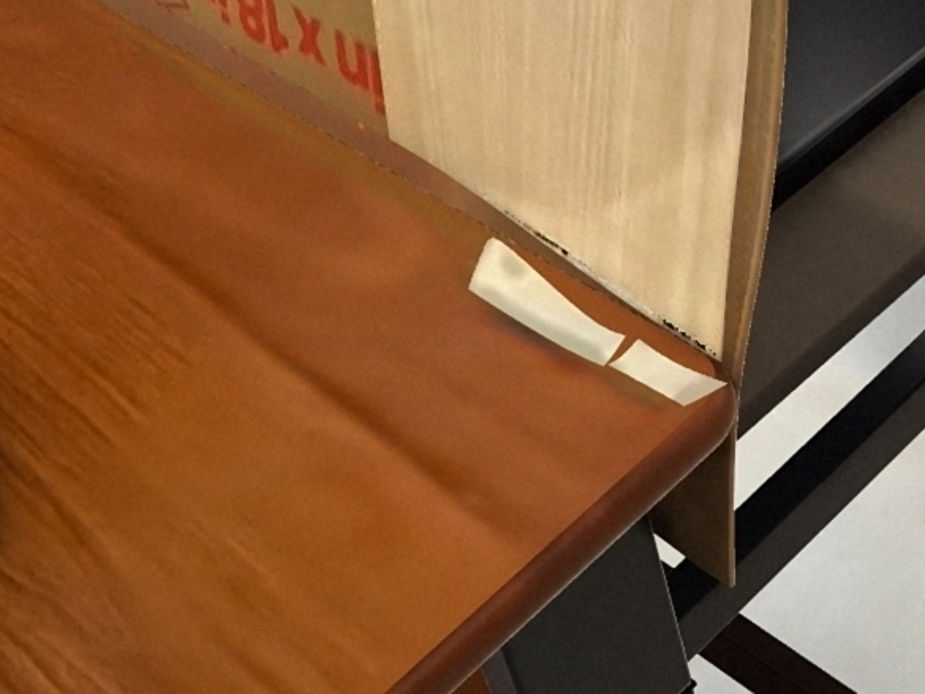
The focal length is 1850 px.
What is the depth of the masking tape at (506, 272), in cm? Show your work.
True size ≈ 1.7 cm
Edge pixels: (529, 328), (555, 289)
Size in pixels = sqrt((555 - 529)^2 + (328 - 289)^2) = 47 px
Depth = focal length * true size / size in pixels = 1850 * 1.7 / 47 = 66.9 cm
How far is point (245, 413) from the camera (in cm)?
68.7
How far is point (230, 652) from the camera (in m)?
0.604
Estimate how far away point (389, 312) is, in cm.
71.1
